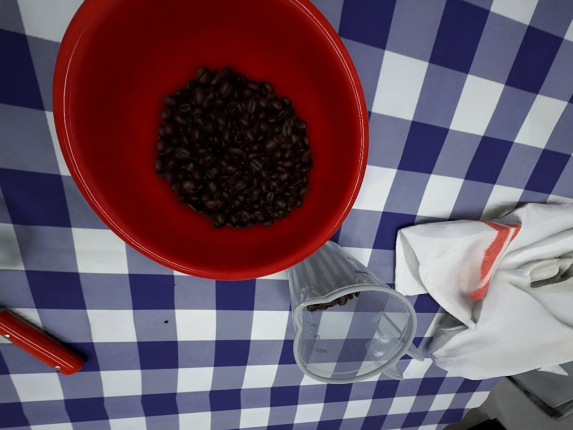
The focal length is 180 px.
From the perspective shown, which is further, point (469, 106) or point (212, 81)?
point (469, 106)

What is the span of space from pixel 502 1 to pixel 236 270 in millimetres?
294

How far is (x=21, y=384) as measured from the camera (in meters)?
0.189

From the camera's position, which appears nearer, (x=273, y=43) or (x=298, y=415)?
(x=273, y=43)

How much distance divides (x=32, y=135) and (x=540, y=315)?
1.569ft

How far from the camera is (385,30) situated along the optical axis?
13.8cm

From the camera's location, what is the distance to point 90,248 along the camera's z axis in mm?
157

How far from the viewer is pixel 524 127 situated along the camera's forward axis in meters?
0.179

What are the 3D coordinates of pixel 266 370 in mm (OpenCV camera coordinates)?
(-26, 203, 233)

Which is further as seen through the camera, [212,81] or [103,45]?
[212,81]

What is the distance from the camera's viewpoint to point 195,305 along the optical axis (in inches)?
7.43

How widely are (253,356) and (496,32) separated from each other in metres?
0.399

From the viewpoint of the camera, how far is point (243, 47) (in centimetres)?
10.9

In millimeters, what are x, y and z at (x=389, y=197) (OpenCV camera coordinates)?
(104, -18, 181)

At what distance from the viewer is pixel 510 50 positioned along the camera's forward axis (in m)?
0.155

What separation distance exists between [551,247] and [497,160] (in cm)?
12.5

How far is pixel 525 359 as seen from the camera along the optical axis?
196 millimetres
